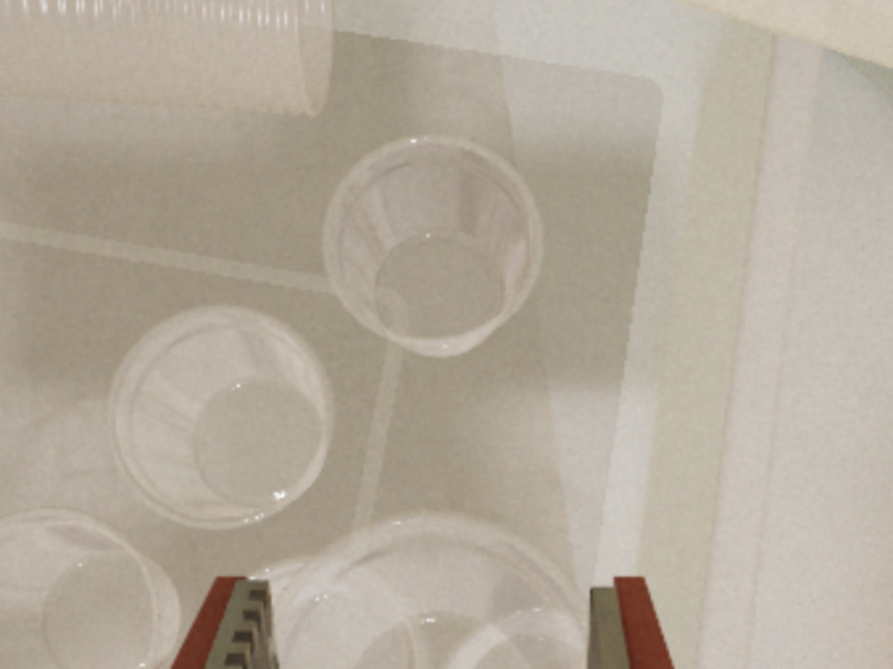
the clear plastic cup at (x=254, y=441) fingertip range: 12.2 centimetres
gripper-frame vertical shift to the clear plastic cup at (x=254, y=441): down by 2.8 centimetres
